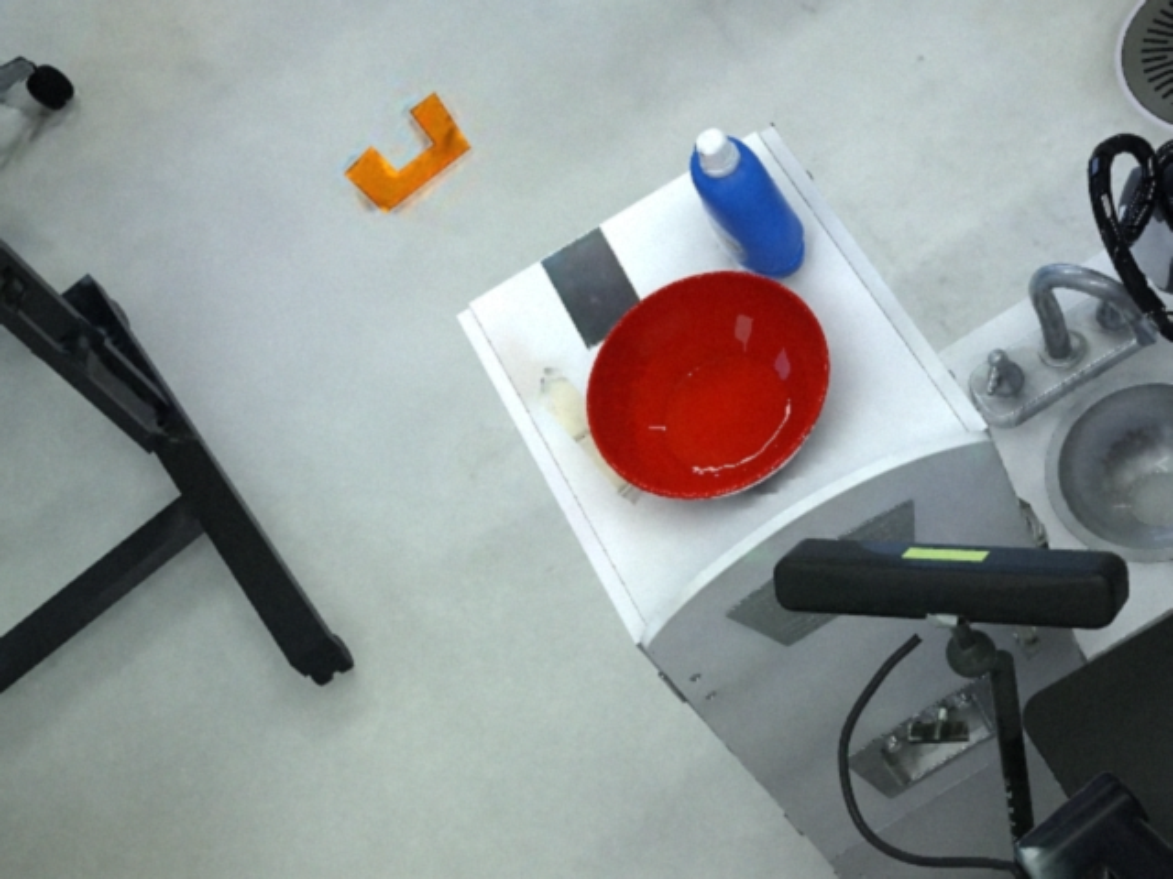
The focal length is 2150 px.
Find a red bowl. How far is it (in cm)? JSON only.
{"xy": [761, 361], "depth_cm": 139.4}
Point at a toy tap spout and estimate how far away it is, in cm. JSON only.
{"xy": [1062, 273], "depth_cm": 160.2}
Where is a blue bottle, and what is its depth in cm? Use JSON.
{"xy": [750, 233], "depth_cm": 137.1}
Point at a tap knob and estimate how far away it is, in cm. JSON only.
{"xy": [1001, 370], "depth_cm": 170.5}
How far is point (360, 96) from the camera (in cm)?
273.5
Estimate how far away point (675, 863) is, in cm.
213.1
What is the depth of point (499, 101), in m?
2.652
